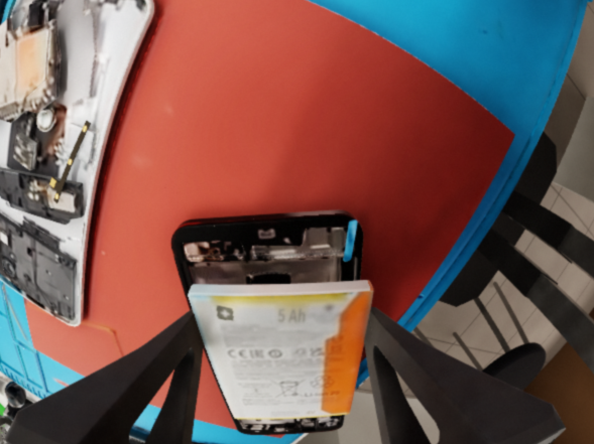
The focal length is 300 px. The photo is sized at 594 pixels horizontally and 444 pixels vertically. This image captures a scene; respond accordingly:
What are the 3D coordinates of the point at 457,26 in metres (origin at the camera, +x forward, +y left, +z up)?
(0.089, -0.065, 0.079)

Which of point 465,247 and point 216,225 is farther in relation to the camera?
point 465,247

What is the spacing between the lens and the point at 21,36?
6.4 centimetres

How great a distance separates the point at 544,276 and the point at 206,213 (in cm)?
50.8

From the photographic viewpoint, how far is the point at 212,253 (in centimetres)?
11.0

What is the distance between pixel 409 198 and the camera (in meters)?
0.11

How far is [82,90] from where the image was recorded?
0.276 ft

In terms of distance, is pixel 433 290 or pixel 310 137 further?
pixel 433 290

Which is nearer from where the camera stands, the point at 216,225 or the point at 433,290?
the point at 216,225

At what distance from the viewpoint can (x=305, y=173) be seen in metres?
0.10

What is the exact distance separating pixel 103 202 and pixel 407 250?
0.13m

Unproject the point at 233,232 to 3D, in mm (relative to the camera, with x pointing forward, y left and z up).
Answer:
(104, 23, -4)

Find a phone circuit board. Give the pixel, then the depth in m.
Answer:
(27, 52), 0.067 m

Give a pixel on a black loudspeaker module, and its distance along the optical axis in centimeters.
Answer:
(25,187), 9.3 centimeters

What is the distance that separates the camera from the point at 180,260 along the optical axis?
0.11 m

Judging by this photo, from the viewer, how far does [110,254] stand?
11.5 centimetres

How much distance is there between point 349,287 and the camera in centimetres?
9.7

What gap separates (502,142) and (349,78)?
7.1cm

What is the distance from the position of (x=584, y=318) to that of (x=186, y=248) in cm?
48.6
